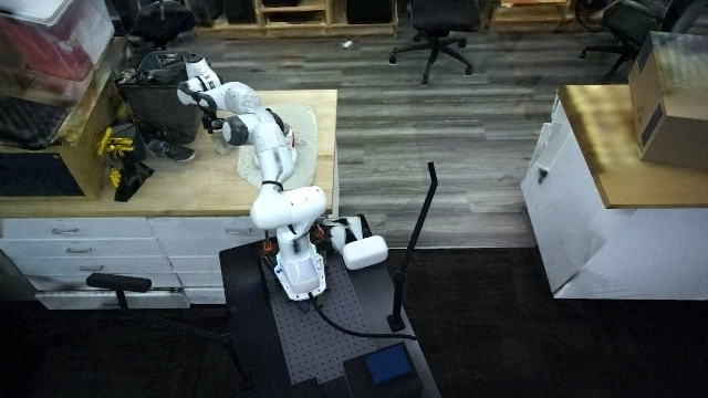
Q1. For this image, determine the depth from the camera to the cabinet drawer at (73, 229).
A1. 2.22 m

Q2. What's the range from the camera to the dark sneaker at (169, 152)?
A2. 2.27 m

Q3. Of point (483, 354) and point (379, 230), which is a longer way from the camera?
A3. point (379, 230)

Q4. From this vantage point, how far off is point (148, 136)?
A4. 2.35 m

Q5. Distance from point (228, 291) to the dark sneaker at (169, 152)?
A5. 0.78 m

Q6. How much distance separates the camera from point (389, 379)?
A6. 1.52 m

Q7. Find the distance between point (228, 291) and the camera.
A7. 1.87 m

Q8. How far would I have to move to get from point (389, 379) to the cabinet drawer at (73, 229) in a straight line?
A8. 1.58 m

